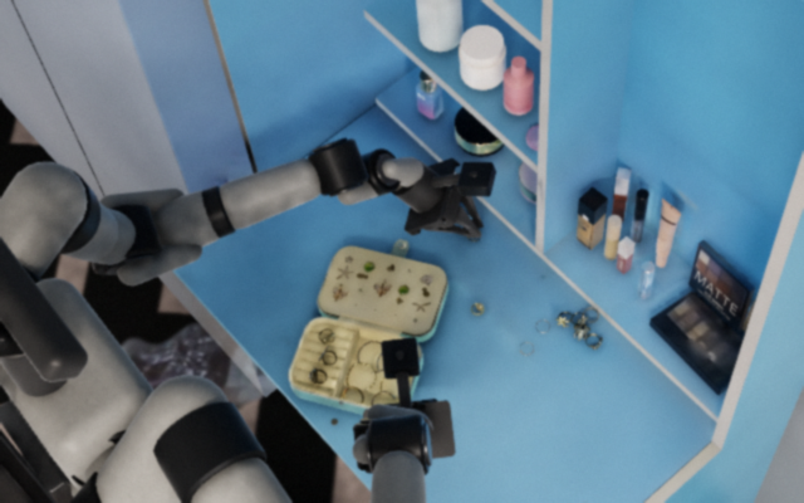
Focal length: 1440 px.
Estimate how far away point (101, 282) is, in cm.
278.0
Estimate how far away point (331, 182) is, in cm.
178.8
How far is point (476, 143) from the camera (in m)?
2.00
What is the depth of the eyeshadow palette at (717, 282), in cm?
187.4
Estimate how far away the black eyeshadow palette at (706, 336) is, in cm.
192.9
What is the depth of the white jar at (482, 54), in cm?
181.7
